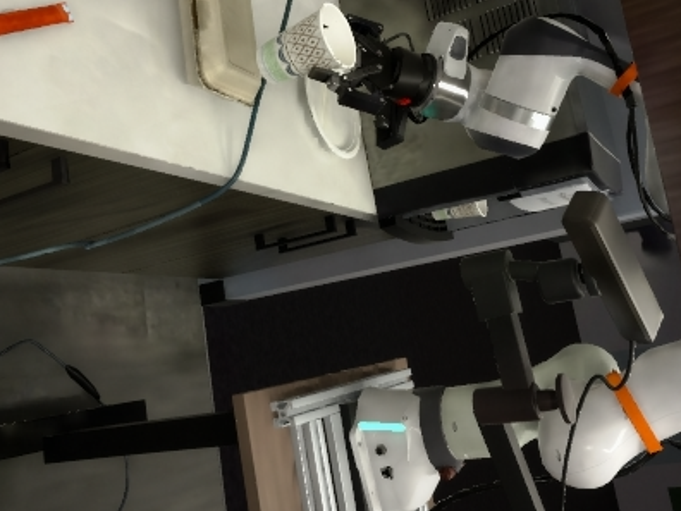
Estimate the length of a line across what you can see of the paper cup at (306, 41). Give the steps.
Real size ≈ 13.3 cm
Edges: (256, 52), (352, 32)
Size in the image = √((352 − 256)² + (52 − 32)²) = 98 px
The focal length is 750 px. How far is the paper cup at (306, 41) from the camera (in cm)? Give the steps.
Distance = focal length × real size / size in the image = 750 × 13.3 / 98 = 101.8 cm
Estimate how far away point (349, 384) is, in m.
1.263
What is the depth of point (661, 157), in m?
0.550
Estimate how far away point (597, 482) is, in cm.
99.1
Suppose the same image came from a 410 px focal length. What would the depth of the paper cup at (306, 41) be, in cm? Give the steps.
Distance = focal length × real size / size in the image = 410 × 13.3 / 98 = 55.6 cm
